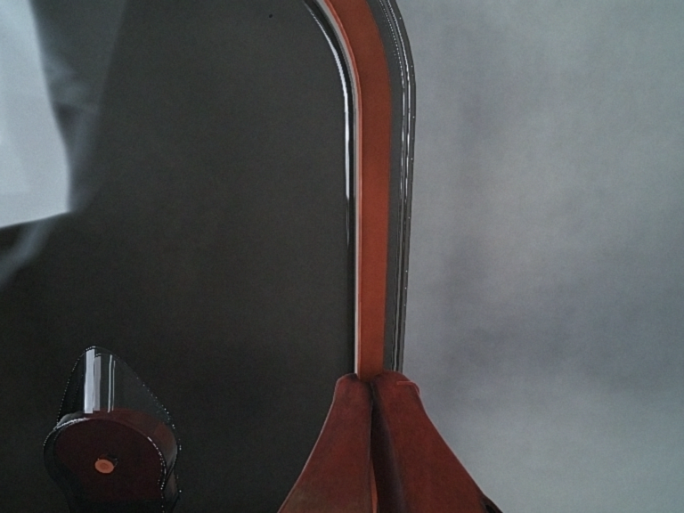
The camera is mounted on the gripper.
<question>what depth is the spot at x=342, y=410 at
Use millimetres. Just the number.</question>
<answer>79</answer>
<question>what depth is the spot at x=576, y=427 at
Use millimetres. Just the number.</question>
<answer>145</answer>
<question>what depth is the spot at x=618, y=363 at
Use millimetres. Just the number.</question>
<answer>135</answer>
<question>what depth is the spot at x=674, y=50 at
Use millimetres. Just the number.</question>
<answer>101</answer>
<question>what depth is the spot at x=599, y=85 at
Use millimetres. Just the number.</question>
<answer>104</answer>
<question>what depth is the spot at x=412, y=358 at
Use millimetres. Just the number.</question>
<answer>134</answer>
